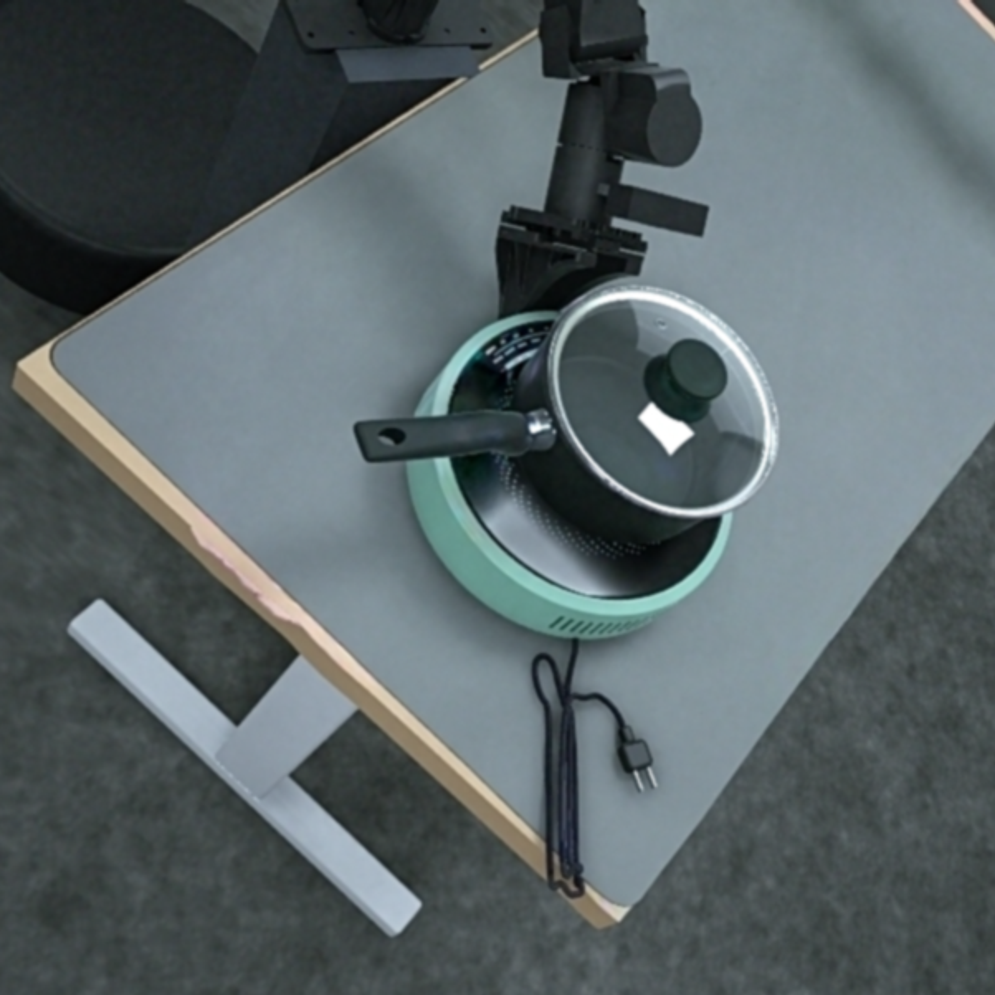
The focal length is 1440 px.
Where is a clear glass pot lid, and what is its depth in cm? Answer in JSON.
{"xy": [668, 394], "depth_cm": 105.3}
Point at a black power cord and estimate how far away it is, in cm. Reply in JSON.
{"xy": [569, 802], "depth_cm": 107.5}
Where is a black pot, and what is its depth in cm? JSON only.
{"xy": [531, 423], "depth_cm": 103.6}
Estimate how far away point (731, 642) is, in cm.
122.6
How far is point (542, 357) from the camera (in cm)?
105.4
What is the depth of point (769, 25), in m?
1.586
